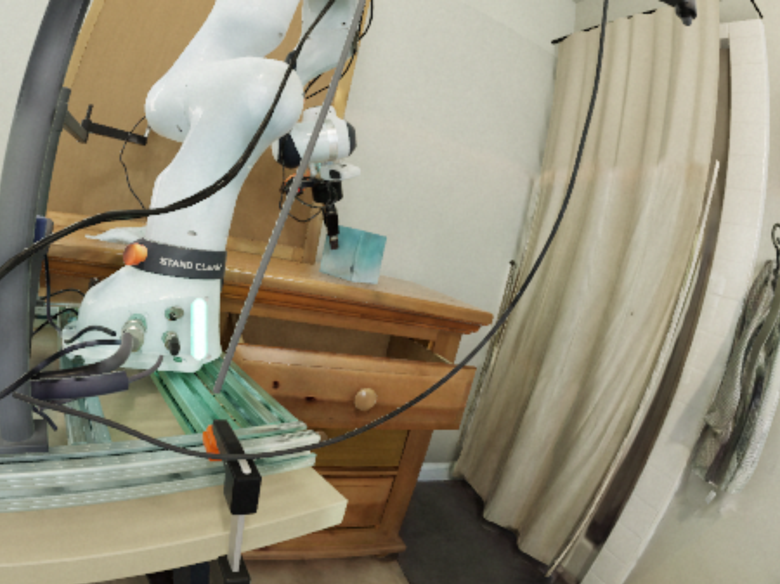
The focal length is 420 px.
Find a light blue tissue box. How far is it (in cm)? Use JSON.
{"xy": [357, 267], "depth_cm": 102.0}
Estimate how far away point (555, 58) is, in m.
1.45
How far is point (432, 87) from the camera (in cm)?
134.1
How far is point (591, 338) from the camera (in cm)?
122.2
